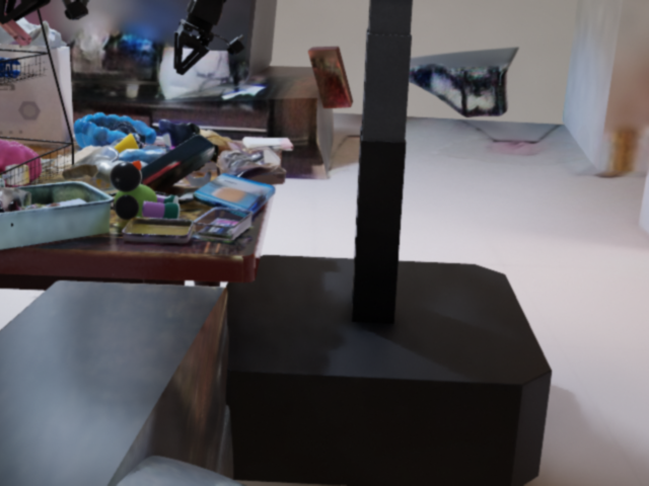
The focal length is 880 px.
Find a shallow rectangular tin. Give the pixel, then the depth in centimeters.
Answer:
(139, 232), 133.0 centimeters

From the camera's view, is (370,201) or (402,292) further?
(402,292)

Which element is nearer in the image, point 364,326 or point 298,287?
point 364,326

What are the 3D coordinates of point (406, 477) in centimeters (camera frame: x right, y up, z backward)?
(14.0, -40.3, -151.0)

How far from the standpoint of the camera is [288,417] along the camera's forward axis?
4.860ft

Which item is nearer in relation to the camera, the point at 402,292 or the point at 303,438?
the point at 303,438

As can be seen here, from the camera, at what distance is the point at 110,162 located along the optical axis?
1.602 meters

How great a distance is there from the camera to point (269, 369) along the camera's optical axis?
1470 mm

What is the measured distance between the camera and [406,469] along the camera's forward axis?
1505mm

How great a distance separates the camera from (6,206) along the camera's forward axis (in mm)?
1263

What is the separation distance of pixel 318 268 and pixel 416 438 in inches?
22.29

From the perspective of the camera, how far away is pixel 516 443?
148.6 cm

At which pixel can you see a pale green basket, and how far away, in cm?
[3,236], 124.0 cm

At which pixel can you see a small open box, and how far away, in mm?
[223, 226], 1313 mm

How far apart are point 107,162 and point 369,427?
666mm

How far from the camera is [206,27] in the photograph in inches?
71.70

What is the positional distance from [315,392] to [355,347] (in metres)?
0.135

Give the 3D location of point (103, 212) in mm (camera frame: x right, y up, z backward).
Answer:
(-331, 46, -1322)

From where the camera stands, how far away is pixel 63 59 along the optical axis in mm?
1892

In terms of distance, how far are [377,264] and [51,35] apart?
2.736 ft
